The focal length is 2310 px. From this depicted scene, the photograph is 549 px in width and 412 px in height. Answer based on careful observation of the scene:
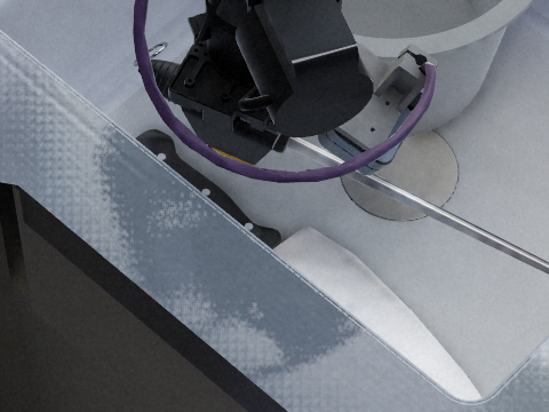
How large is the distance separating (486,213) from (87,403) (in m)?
0.298

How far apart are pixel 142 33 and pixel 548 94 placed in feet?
1.555

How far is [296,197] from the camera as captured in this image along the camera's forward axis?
59.99 inches

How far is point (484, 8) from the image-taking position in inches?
62.41

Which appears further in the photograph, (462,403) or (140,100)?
(140,100)

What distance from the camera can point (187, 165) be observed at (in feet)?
4.978

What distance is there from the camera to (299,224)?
1.512 m

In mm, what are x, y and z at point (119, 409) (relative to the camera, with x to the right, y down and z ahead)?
(-102, 133, 1519)

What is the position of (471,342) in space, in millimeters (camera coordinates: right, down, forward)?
(125, 87, 1467)

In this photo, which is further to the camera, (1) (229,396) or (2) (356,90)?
(1) (229,396)

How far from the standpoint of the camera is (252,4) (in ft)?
3.939

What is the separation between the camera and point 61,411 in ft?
5.303

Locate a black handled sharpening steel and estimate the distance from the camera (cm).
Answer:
[407, 199], 139.5 cm

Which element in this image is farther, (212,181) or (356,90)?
(212,181)

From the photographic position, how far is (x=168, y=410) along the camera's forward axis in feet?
4.701

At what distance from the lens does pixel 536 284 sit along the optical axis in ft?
4.888

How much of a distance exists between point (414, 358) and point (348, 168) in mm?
269

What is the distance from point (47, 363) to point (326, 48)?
464 millimetres
